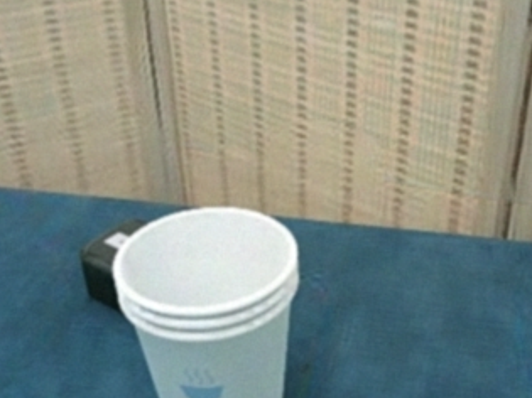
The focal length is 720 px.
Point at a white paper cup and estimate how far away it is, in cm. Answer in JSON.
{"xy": [254, 262], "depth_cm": 32.3}
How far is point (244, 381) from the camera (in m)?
0.289
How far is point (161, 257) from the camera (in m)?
0.311
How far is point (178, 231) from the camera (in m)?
0.312
